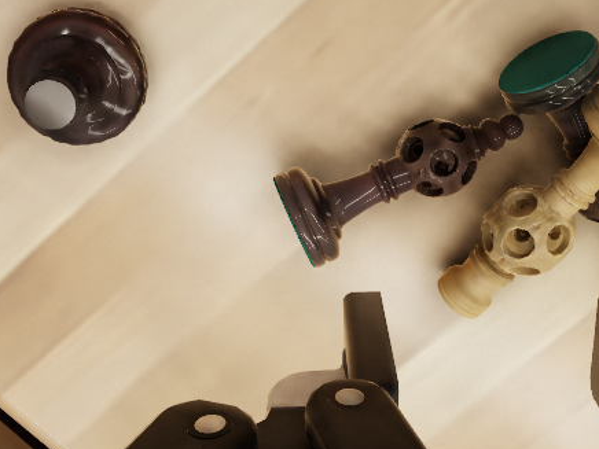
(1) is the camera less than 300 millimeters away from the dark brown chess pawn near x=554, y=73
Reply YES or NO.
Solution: YES
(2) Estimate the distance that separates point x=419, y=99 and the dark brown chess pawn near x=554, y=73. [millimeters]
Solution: 41
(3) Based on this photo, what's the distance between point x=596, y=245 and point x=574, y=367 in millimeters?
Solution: 42
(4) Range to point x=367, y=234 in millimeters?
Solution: 268
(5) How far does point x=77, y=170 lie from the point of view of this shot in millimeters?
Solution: 259
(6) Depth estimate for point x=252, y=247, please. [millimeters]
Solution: 269
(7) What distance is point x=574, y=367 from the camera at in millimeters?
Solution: 285
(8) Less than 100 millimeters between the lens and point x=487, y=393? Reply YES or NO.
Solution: NO
